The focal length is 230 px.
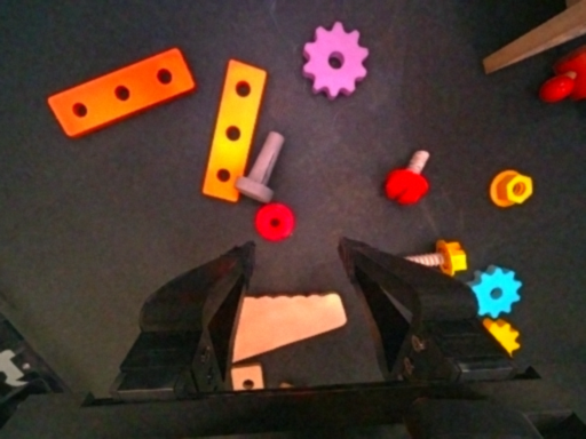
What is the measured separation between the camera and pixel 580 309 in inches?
9.77

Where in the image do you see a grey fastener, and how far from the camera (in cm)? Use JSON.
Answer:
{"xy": [266, 165], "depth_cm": 18.2}

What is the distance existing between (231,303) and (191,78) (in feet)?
0.579

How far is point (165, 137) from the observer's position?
19.2 centimetres

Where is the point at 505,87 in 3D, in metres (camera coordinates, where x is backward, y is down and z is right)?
(-0.204, -0.119, 0.192)

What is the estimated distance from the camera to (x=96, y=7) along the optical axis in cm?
17.4

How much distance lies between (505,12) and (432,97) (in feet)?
0.298

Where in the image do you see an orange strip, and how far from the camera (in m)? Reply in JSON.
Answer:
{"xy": [103, 96], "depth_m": 0.178}

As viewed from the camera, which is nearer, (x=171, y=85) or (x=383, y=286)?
(x=383, y=286)

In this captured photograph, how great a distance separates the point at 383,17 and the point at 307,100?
0.091 m

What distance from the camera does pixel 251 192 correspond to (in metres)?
0.171

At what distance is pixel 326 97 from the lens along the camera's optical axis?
0.196 meters

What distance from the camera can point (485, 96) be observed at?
0.670 ft

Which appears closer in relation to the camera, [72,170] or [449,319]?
[449,319]

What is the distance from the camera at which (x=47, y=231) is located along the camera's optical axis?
7.80 inches

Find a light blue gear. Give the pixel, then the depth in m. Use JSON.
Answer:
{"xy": [485, 278], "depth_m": 0.224}

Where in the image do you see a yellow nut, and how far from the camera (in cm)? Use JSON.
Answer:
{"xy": [504, 194], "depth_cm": 21.0}

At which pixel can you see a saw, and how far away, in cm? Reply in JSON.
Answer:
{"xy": [315, 310], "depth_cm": 22.0}

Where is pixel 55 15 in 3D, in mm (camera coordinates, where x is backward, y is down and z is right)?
(-173, -156, -182)

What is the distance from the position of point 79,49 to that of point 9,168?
0.374ft

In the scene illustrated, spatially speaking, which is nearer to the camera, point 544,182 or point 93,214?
point 93,214

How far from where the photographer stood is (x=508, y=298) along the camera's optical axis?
22.9 cm
